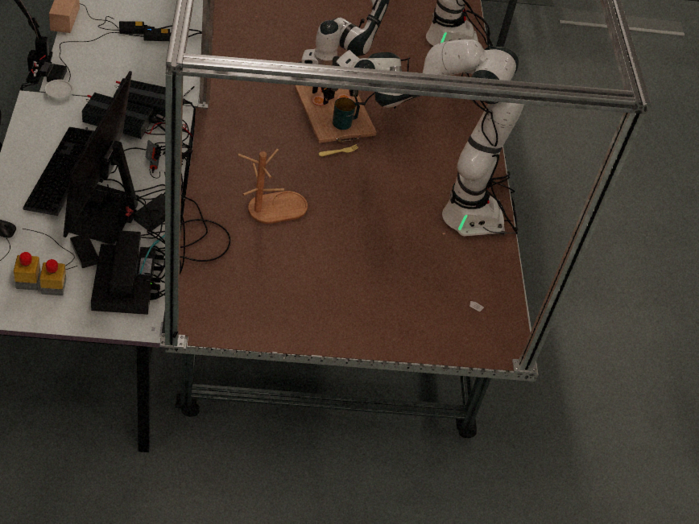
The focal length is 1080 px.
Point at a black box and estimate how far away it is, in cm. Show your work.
Pixel: (113, 292)
Opposite edges: (123, 313), (133, 231)
Apparent span = sqrt((133 - 123)^2 + (313 - 231)^2) = 83 px
True span ≈ 28.3 cm
Depth = focal length * true span / apparent span = 1080 * 28.3 / 83 = 368.2 cm
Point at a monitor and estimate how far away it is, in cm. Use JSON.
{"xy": [96, 162], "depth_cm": 356.3}
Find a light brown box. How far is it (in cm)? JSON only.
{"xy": [69, 3], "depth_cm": 448.2}
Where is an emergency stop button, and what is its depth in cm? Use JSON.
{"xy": [55, 282], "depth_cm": 350.7}
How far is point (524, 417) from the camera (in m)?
4.275
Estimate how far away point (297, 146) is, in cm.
413.3
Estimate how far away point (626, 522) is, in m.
3.998
